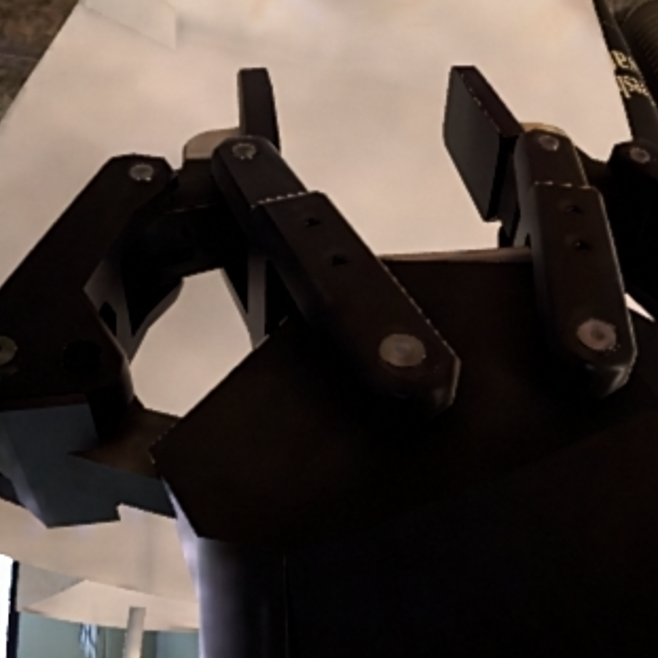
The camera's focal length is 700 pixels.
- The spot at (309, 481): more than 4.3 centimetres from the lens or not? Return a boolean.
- True
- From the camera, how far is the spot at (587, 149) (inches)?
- Close to 10.2 inches.
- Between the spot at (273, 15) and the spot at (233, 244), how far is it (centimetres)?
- Somewhere around 19.6 centimetres.
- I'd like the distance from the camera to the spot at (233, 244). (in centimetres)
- The depth is 12.6 centimetres.
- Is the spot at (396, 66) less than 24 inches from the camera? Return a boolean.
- True
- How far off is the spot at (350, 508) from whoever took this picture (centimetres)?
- Close to 7.5 centimetres.
